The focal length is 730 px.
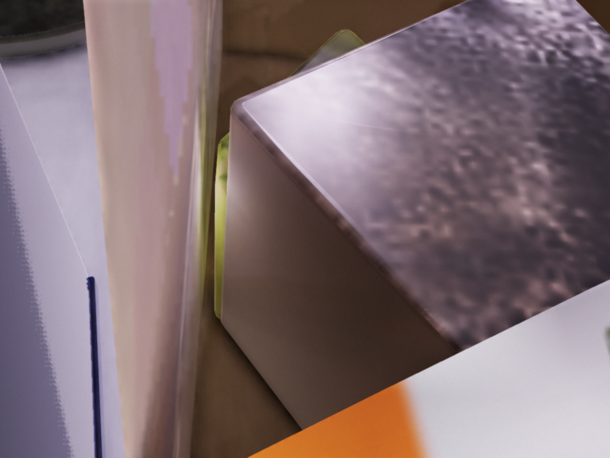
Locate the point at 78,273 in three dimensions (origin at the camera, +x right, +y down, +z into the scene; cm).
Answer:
(-5.7, 1.1, 18.4)

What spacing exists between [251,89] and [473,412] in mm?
247

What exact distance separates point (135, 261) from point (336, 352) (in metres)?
0.103

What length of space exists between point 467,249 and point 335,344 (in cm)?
4.6

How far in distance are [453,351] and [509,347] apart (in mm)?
34

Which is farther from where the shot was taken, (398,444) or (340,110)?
(340,110)

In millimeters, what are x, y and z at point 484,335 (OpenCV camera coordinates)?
(34, 20, 139)

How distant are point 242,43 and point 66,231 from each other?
0.178 metres

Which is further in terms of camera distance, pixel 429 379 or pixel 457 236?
pixel 457 236

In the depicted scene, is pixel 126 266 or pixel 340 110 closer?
pixel 126 266

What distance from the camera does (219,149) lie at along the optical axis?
206 millimetres

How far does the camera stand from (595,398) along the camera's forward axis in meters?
0.102

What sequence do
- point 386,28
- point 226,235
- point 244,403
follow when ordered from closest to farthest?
point 226,235 → point 244,403 → point 386,28

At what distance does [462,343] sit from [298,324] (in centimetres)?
6.5

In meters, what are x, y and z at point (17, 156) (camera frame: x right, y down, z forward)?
(-0.055, -0.014, 0.141)

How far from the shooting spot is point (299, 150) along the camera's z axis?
0.544 feet

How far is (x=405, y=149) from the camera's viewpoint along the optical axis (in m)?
0.169

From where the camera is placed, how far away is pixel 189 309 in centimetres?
18.4

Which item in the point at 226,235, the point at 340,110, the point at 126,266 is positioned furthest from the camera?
the point at 226,235

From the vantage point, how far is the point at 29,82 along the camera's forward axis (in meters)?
0.318

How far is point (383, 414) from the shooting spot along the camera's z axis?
97 mm

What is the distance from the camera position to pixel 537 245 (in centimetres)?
15.4

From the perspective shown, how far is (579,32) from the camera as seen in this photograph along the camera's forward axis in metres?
0.199
